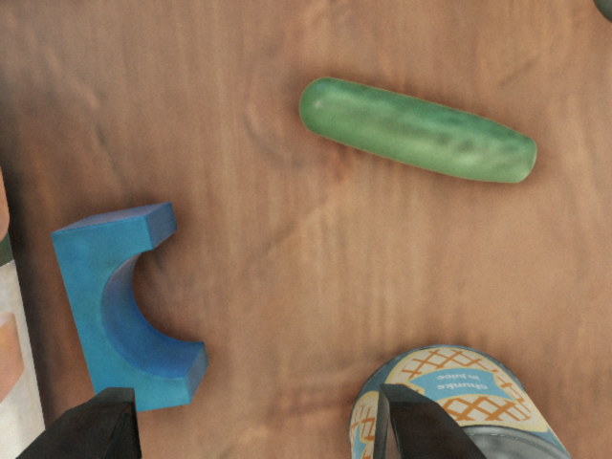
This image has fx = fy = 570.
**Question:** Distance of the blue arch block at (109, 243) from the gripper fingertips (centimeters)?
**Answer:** 7.5 cm away.

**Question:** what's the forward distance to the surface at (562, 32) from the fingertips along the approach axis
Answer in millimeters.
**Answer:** Roughly 78 mm.

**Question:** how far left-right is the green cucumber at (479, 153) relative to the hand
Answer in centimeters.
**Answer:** Close to 6.0 cm right.

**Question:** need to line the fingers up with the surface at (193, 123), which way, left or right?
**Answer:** Left.

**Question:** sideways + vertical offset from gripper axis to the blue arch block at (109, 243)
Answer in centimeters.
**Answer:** It's 4.7 cm left and 2.7 cm up in the gripper's frame.

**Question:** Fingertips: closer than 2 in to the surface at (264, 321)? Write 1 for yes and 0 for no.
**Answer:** 0

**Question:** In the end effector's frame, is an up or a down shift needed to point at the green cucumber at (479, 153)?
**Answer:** For pointing at the green cucumber at (479, 153), the required vertical shift in the tool frame is up.

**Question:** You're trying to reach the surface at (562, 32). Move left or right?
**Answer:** Right!

